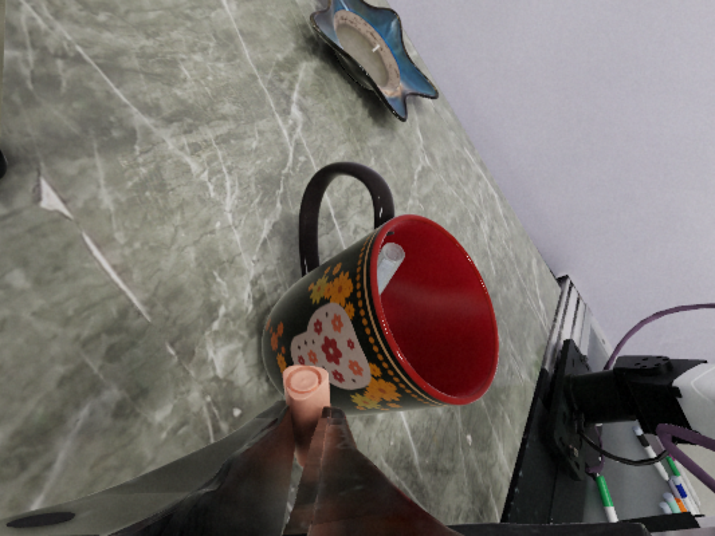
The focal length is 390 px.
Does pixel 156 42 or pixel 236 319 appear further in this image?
pixel 156 42

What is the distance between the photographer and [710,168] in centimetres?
59.6

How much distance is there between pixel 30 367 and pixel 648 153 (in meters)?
0.789

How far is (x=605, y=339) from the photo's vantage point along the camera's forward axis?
76.0cm

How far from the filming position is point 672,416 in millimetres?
409

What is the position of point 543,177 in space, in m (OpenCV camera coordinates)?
(0.337, -0.164, 0.715)

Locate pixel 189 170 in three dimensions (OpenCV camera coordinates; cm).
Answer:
(-12.2, -7.1, 28.4)

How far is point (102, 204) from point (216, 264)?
0.076 meters

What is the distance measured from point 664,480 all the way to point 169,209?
3.000ft

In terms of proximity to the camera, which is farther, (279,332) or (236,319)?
(236,319)

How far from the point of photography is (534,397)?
507 millimetres

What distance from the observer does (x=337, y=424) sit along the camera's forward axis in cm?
9.2

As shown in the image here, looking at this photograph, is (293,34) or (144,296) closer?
(144,296)

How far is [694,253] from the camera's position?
0.655 metres

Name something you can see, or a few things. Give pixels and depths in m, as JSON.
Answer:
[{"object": "mug", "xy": [456, 359], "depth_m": 0.248}, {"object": "blue star shaped dish", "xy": [349, 28], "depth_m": 0.500}]

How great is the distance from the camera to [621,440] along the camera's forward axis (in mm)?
639

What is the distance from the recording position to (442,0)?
67.3 cm

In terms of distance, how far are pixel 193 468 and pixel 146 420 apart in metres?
0.183
